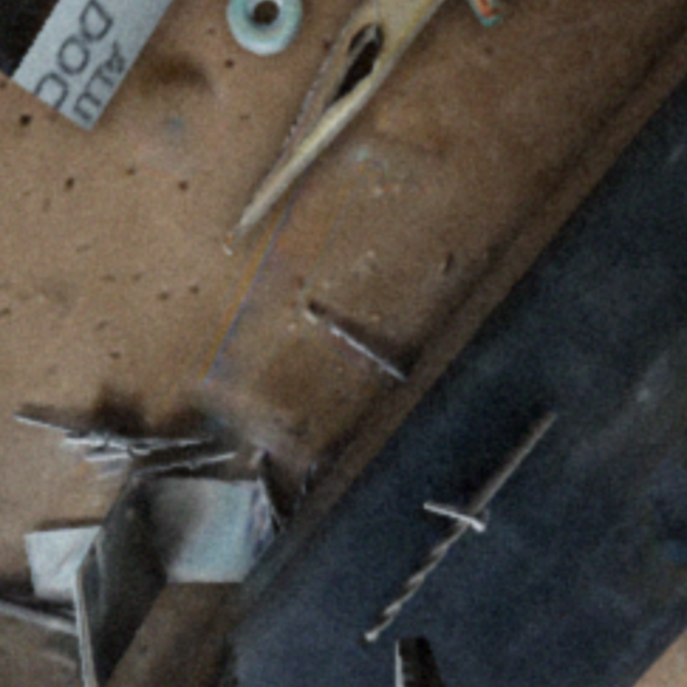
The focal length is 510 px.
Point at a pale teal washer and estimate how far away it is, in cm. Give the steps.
Position in the image: (284, 29)
Opposite edges: (226, 11), (302, 11)
Apparent size = 302 - 226 = 76 px
Physical size ≈ 2.6 cm
Distance = focal length * physical size / apparent size = 510 * 2.6 / 76 = 17.4 cm
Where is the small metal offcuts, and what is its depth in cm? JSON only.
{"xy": [117, 589], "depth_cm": 16.9}
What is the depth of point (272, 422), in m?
0.19
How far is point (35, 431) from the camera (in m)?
0.19
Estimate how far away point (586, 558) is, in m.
0.15
